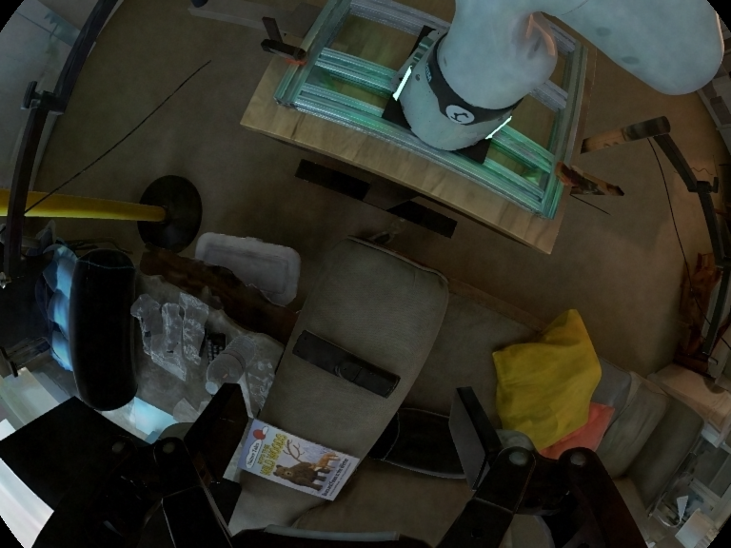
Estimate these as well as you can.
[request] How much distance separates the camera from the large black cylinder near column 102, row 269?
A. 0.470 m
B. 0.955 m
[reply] A
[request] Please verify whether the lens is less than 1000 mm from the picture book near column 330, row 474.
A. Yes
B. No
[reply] A
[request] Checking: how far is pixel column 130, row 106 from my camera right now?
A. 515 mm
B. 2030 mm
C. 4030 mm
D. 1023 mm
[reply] D
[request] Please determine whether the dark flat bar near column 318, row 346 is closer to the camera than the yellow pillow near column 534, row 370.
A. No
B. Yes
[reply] B
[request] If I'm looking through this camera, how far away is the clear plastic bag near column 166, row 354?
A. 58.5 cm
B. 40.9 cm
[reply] A
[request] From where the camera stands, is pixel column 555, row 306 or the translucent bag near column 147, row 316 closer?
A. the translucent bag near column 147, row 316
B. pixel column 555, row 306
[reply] A
